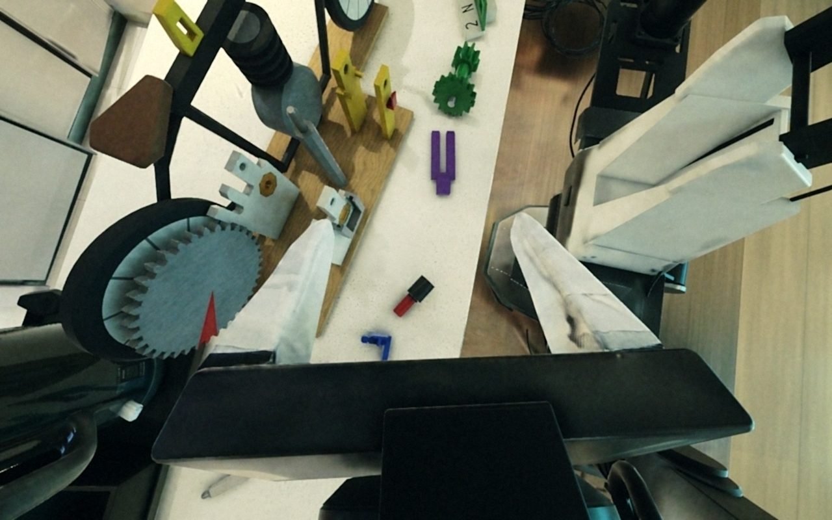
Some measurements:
Query: Tell me how much farther the gripper must advance to line up with the blue l-shaped bracket at 384,340. Give it in meters. Format: JSON
Result: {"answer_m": 0.067}
Query: My fingers vs the model two-wheeler at 329,143: how far apart, left to right? Give it in meters. Format: JSON Count left as positive.
Result: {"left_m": 0.123}
Query: Advance the TCP 0.49 m along its approach direction: would it remain short of the model two-wheeler at 329,143? Format: JSON
Result: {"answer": false}
Query: Along the approach axis only, how far from the fingertips to the purple forked block at 443,179? Give it in meters. Format: JSON
Result: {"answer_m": 0.260}
Query: How far to the left or right of where the gripper is pointing is point 435,67? Give it in meters. Format: JSON Use signs: + is left.
Result: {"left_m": -0.046}
Query: Distance between end-effector fingertips and the black red peg at 419,285? Give it in meters. Format: JSON
Result: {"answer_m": 0.211}
Query: How far to the left or right of where the gripper is pointing is the purple forked block at 443,179? Give it in meters. Format: JSON Count left as positive.
Result: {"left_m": -0.050}
